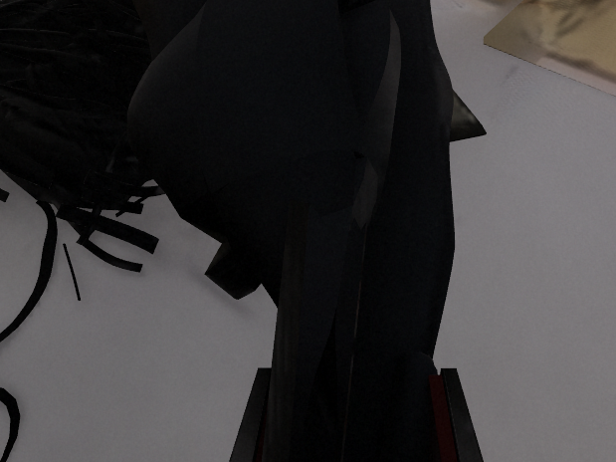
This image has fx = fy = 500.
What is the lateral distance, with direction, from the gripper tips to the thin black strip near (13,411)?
20.6 cm left

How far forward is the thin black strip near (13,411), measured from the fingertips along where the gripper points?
12.0 cm

